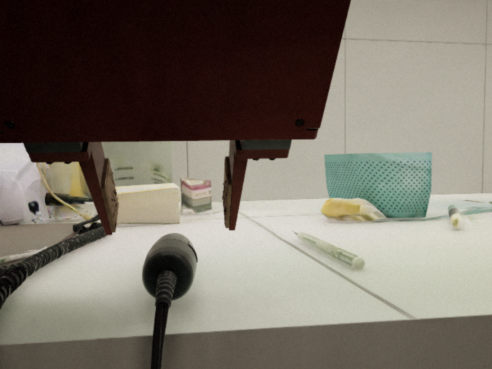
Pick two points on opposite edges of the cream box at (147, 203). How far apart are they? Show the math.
Actual size ≈ 4.8 cm
Opposite edges: (147, 184), (147, 224)
Apparent size = 224 - 184 = 40 px
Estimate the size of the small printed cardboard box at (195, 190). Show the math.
Actual size ≈ 4.9 cm
Opposite edges: (195, 178), (195, 213)
Apparent size = 213 - 178 = 35 px
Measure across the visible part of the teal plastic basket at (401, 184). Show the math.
Actual size ≈ 14.1 cm
Opposite edges: (326, 185), (431, 185)
Apparent size = 431 - 326 = 105 px
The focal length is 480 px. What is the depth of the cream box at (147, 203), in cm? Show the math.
Depth = focal length * actual size / apparent size = 480 * 4.8 / 40 = 57.6 cm
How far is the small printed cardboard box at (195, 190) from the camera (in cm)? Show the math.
Depth = focal length * actual size / apparent size = 480 * 4.9 / 35 = 67.2 cm
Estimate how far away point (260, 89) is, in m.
0.20
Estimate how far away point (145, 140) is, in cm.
20.9
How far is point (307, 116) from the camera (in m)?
0.21
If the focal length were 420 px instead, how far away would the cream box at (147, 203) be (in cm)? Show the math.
Depth = focal length * actual size / apparent size = 420 * 4.8 / 40 = 50.4 cm
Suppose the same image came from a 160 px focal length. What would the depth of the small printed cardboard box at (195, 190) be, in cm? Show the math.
Depth = focal length * actual size / apparent size = 160 * 4.9 / 35 = 22.4 cm
